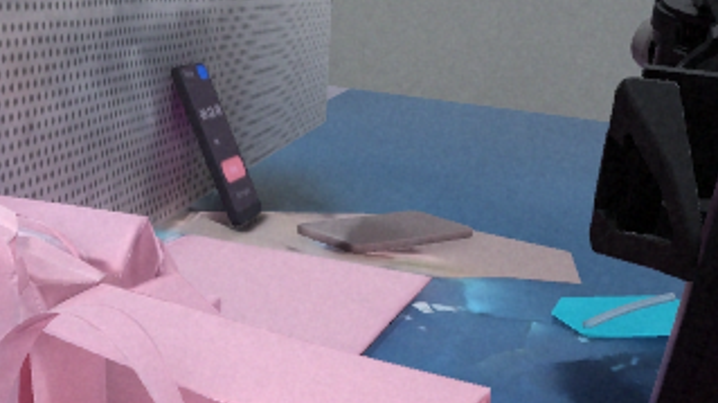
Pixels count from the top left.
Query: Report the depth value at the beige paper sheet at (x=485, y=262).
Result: From the lens, the beige paper sheet at (x=485, y=262) is about 977 millimetres away.
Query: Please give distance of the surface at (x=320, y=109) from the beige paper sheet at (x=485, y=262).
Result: Measured in 3D, the distance from the surface at (x=320, y=109) to the beige paper sheet at (x=485, y=262) is 757 millimetres.
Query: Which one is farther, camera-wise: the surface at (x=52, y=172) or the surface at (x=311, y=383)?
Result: Of the pair the surface at (x=52, y=172) and the surface at (x=311, y=383), the one farther out is the surface at (x=52, y=172).
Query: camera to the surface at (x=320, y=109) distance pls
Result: The range from the camera to the surface at (x=320, y=109) is 1691 millimetres.
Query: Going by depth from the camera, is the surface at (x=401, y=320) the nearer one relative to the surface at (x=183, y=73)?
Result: yes
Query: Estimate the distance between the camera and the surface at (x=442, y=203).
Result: The surface at (x=442, y=203) appears at a camera distance of 1212 millimetres.
